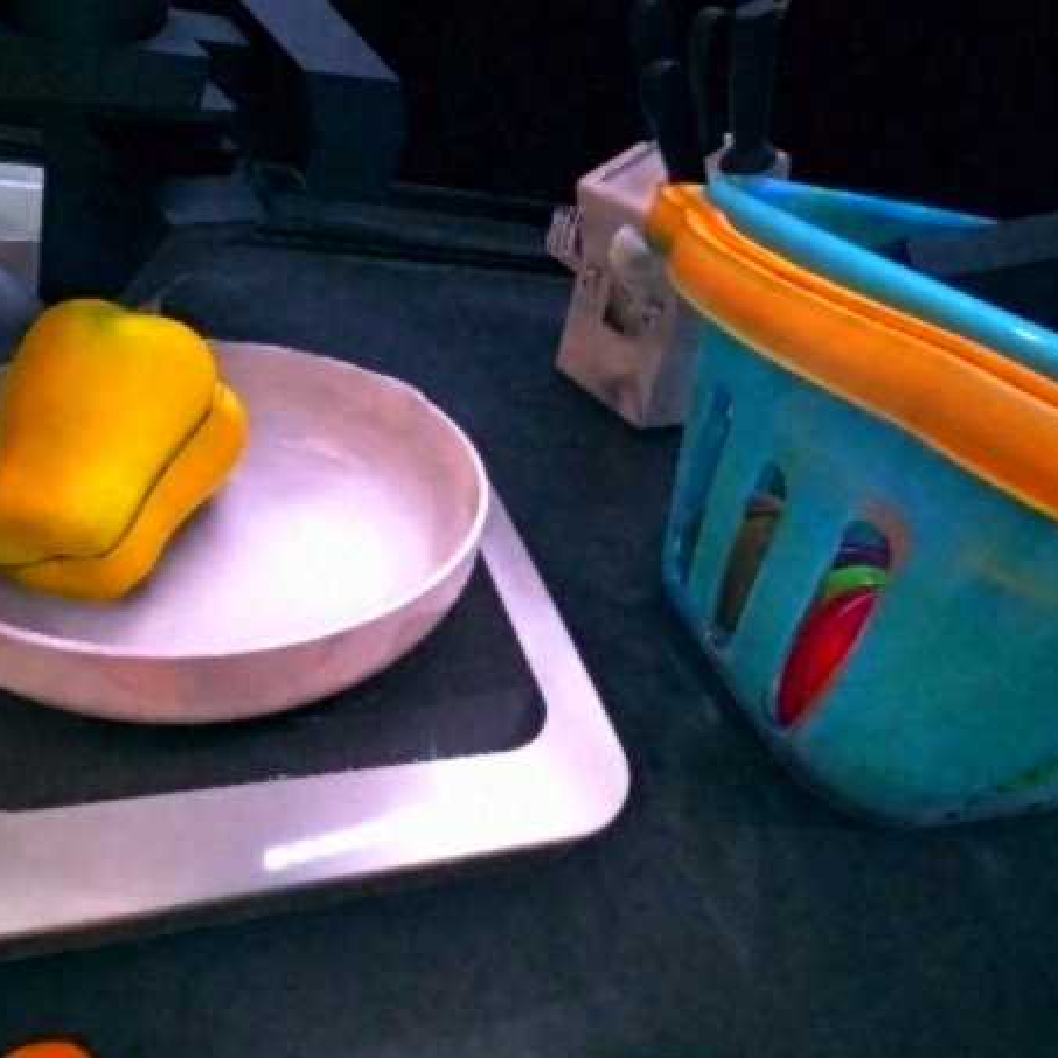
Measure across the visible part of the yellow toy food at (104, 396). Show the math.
Real size ≈ 5.2 cm
Edge pixels: (61, 555), (129, 310)
Size in the image = √((129 - 61)² + (555 - 310)²) = 254 px
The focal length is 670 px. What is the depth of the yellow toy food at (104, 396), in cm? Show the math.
Distance from the camera = focal length · real size / size in the image = 670 · 5.2 / 254 = 13.7 cm
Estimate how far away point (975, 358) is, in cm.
9.8
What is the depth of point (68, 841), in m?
0.11
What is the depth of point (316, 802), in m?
0.12
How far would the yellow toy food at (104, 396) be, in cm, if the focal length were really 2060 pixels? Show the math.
Distance from the camera = focal length · real size / size in the image = 2060 · 5.2 / 254 = 42.2 cm
